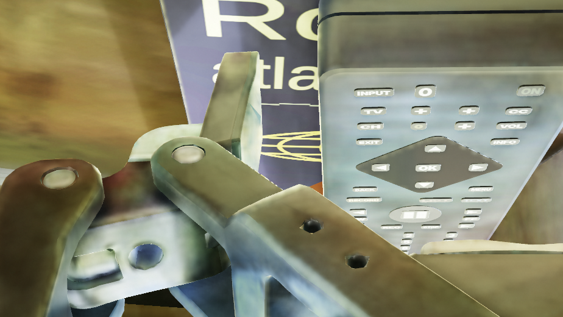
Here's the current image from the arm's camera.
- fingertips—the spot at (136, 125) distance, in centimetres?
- 16.5 centimetres
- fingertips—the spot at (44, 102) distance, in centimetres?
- 17.2 centimetres
